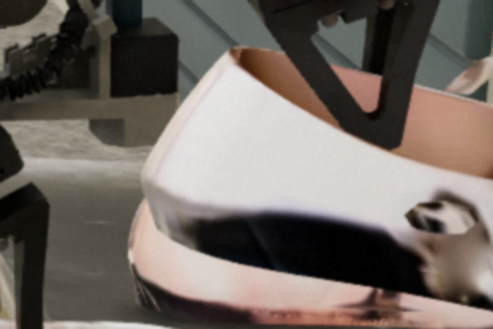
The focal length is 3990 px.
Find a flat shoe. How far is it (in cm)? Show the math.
Position in the image: (343, 215)
Endpoints: (434, 298), (479, 60)
Size in pixels = sqrt((479 - 434)^2 + (298 - 60)^2) = 242 px
Real size ≈ 8.9 cm
Distance = focal length * real size / size in pixels = 3990 * 8.9 / 242 = 146.7 cm
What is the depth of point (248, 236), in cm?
135.7
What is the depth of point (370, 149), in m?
1.346
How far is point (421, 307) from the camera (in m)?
1.774
